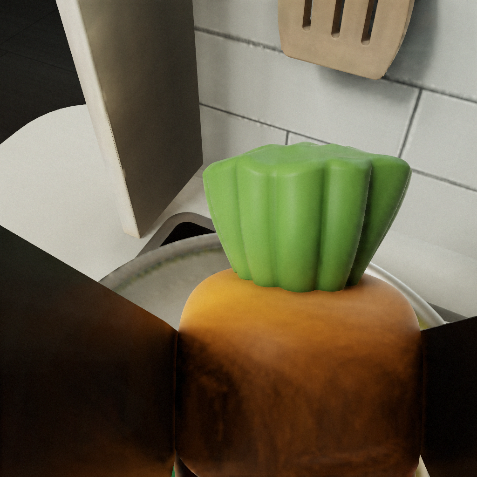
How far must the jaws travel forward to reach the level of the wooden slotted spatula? ~11.5 centimetres
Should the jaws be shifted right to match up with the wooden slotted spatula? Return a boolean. true
